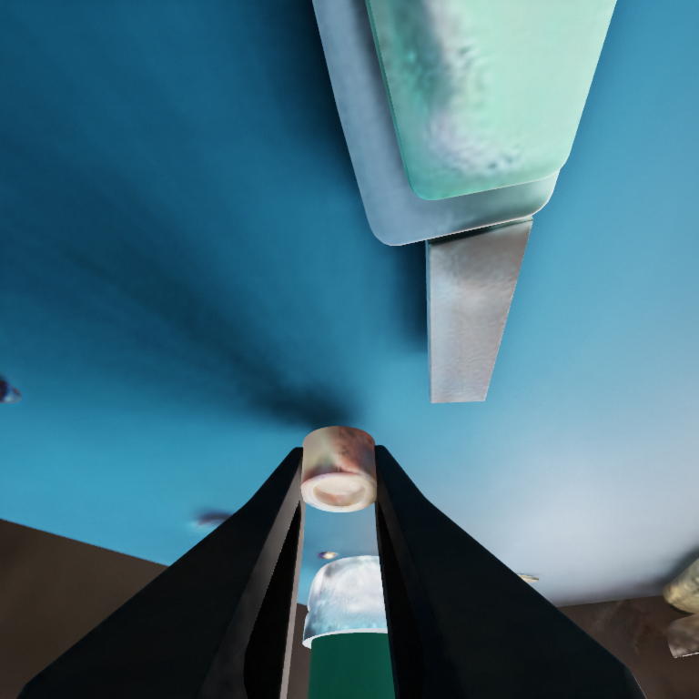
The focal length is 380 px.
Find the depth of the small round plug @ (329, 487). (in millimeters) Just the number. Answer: 108
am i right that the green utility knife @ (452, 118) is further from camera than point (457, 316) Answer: no
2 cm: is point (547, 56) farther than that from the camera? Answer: yes
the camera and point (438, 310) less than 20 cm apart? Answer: yes
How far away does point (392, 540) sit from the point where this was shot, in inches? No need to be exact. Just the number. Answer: 3
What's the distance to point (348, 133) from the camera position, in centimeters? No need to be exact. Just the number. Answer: 5
